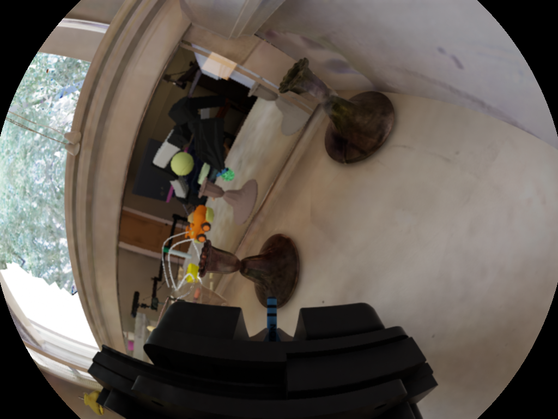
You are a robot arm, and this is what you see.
* **the dark candlestick holder located at column 283, row 273 depth (from camera):** 206 millimetres
* **range the dark candlestick holder located at column 283, row 273 to point column 106, row 66:** 294 millimetres
* **point column 155, row 27 distance from viewpoint:** 119 millimetres
* **distance camera to point column 231, row 178:** 257 millimetres
